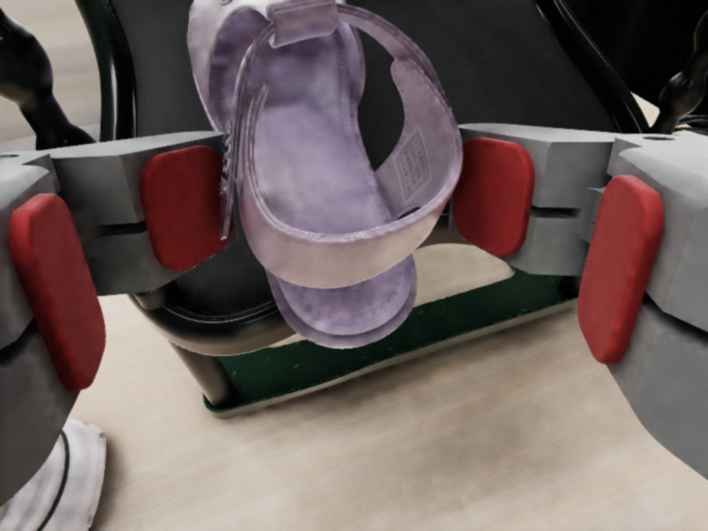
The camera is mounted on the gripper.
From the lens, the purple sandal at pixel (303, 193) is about 15.1cm away.
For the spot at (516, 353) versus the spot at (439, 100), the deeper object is the spot at (516, 353).
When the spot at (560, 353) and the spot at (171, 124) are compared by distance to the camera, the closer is the spot at (171, 124).
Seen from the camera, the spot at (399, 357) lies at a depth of 26.1cm.
